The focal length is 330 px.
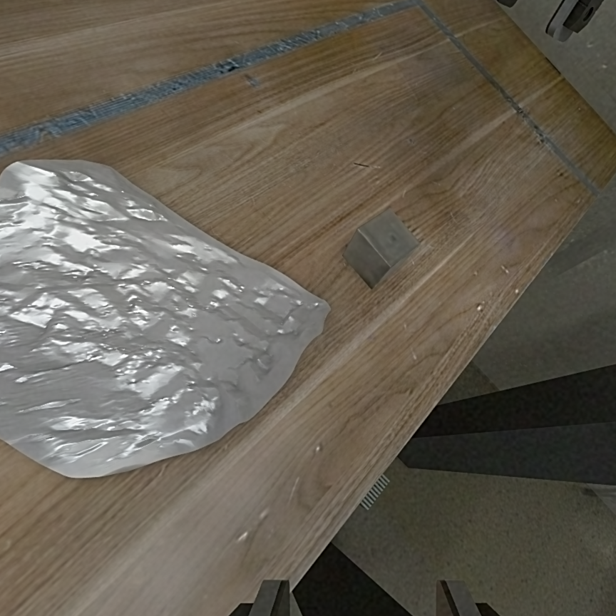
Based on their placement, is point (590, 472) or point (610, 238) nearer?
point (590, 472)

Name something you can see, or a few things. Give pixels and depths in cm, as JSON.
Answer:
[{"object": "grey block", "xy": [379, 249], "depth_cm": 34.4}, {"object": "aluminum foil", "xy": [149, 307], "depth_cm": 32.3}]

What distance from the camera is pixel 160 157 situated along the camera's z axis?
39.7 cm

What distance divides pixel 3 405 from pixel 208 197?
0.251 m

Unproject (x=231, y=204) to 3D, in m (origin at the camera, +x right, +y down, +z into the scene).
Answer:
(-0.075, -0.106, 0.392)

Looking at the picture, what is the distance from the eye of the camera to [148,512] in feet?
0.861

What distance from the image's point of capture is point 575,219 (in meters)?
0.526

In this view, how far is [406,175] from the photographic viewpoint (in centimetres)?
47.2

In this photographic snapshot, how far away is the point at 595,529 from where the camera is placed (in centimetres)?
114.1

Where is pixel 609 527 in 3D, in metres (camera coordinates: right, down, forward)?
(1.310, 0.948, 1.155)

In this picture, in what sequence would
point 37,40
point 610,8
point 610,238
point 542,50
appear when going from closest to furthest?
point 37,40 → point 610,8 → point 542,50 → point 610,238

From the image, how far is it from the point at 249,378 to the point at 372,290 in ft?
0.580

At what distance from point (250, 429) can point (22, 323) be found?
19.2cm

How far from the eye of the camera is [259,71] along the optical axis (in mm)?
482

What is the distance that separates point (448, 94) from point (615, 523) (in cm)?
180.2

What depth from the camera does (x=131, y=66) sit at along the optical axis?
43.7 centimetres

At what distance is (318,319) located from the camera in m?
0.329

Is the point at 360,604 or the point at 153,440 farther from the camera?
the point at 360,604
